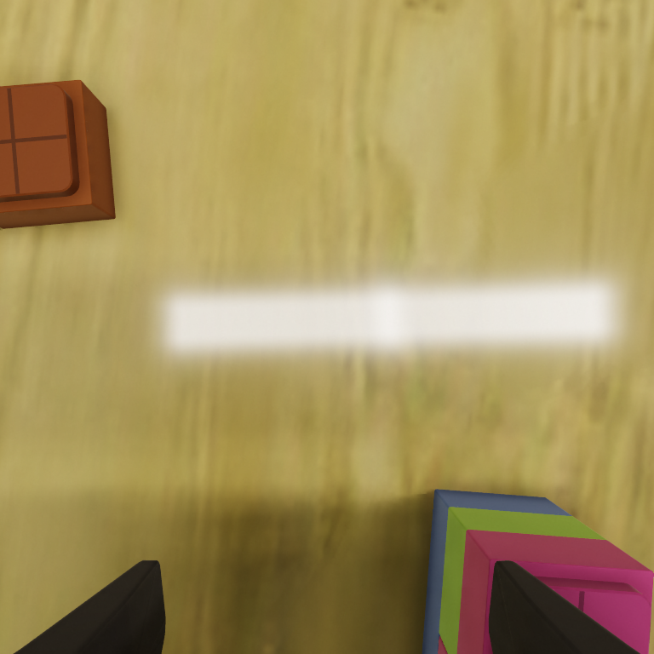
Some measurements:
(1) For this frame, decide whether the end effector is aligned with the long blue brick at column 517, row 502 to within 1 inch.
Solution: nope
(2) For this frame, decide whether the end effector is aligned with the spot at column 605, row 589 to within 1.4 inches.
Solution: nope
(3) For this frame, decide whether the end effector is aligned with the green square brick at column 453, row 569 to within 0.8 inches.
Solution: nope
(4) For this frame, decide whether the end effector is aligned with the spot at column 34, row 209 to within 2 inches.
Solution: nope
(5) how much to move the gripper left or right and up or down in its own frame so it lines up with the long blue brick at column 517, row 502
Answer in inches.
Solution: 2.0 inches to the right and 1.0 inches down
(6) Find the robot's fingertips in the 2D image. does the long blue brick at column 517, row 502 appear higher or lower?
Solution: higher
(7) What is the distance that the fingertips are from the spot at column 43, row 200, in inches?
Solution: 4.6 inches
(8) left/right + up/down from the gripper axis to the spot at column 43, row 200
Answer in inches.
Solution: 2.8 inches to the left and 2.1 inches up
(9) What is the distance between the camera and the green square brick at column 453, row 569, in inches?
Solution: 5.9 inches
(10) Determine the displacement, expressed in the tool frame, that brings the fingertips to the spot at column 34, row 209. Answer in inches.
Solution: 2.9 inches to the left, 2.0 inches up and 3.0 inches forward
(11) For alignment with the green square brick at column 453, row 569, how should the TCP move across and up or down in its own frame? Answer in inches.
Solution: 1.2 inches to the right and 1.1 inches down
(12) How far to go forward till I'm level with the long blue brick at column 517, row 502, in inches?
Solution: 2.4 inches
